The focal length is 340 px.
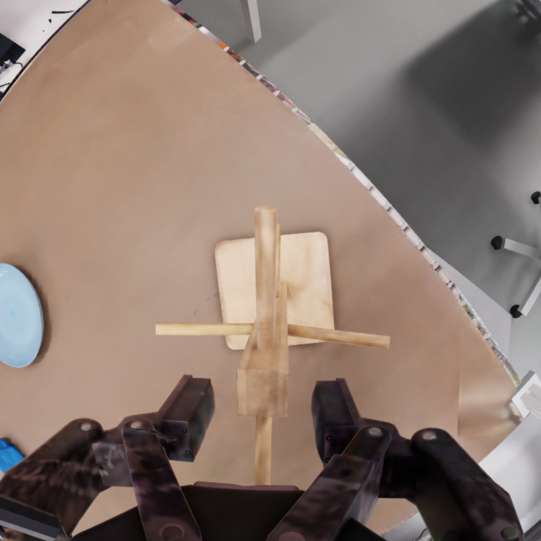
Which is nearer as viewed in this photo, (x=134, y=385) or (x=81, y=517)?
(x=81, y=517)

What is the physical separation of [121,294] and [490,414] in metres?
0.68

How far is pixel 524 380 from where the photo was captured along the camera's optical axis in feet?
1.59

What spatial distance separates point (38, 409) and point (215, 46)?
0.75m

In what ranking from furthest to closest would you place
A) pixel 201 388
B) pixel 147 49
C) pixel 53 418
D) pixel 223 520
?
pixel 53 418 > pixel 147 49 > pixel 201 388 > pixel 223 520

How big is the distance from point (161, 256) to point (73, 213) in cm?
18.1

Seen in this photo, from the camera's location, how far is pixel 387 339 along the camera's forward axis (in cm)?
23.8

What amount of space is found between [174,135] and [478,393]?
0.66 meters

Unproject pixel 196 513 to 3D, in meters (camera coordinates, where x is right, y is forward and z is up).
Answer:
(-0.019, 0.068, -0.060)

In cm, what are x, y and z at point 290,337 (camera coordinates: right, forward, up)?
(2.9, 48.4, -9.8)

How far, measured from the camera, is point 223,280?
48.2 cm

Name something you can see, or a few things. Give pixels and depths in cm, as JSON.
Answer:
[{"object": "light wooden mug rack", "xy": [267, 315], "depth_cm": 17.1}]

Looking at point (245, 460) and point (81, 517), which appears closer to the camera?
point (81, 517)

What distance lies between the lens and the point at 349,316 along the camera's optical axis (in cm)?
49.0

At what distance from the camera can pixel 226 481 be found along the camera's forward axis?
527mm

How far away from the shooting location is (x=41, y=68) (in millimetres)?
480

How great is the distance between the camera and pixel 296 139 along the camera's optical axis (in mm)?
472

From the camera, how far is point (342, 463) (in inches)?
3.24
